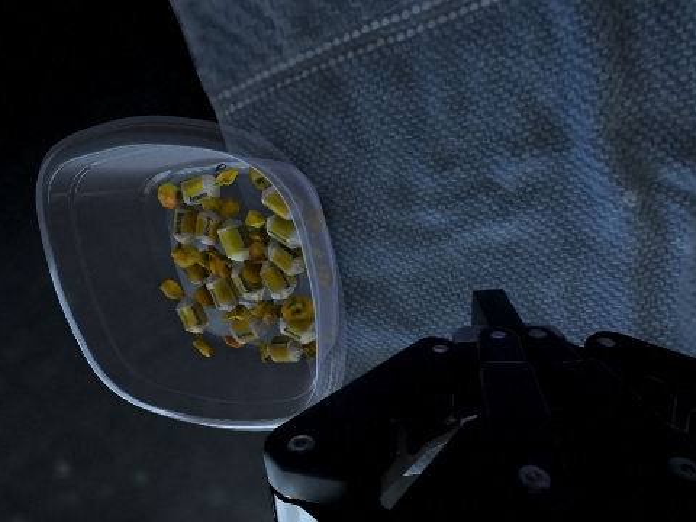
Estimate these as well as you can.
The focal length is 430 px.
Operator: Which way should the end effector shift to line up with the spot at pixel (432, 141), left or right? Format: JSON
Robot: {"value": "left"}
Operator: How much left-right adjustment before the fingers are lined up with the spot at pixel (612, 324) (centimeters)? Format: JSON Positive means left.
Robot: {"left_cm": -8.7}
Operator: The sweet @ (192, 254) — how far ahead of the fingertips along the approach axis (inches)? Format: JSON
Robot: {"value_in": 4.1}
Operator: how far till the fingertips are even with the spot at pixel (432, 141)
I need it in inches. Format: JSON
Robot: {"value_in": 3.3}
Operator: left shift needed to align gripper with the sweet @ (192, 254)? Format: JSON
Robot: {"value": true}
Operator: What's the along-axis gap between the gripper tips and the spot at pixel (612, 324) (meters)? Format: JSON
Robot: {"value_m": 0.063}
